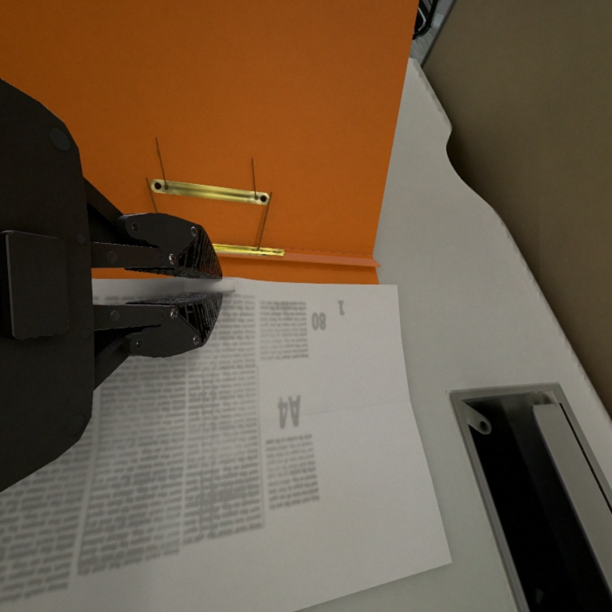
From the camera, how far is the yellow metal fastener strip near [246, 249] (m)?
0.261 metres
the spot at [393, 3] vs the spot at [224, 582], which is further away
the spot at [393, 3]
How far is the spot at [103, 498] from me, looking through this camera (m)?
0.164 metres
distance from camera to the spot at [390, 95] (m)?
0.260 metres
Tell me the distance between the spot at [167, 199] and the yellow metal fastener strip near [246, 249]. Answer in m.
0.081 metres
